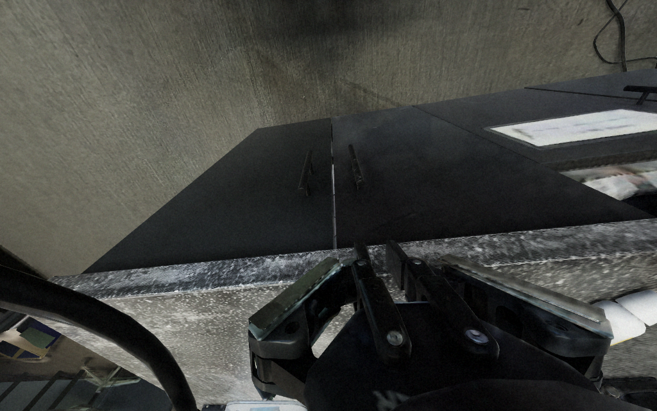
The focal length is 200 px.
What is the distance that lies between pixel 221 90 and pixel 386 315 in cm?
104.9

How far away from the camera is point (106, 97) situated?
2.845 feet

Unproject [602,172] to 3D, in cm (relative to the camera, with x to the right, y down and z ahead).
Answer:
(49.3, -5.9, 36.4)

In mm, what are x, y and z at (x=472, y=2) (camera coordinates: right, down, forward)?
(499, -703, 701)

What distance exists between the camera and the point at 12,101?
87.7 cm

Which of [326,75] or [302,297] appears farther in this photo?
[326,75]

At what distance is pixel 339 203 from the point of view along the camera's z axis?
0.955 ft

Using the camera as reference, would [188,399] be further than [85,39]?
No

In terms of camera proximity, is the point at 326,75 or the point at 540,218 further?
the point at 326,75

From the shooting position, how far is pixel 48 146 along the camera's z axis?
38.81 inches

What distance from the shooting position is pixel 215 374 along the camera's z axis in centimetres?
30.2

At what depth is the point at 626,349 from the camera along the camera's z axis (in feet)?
0.813

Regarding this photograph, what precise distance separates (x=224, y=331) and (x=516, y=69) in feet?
4.075

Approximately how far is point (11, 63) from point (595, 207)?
1.748 m

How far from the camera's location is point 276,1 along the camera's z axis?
2.305 ft

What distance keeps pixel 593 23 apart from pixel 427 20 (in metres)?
0.599

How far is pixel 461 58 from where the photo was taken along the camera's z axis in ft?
2.583
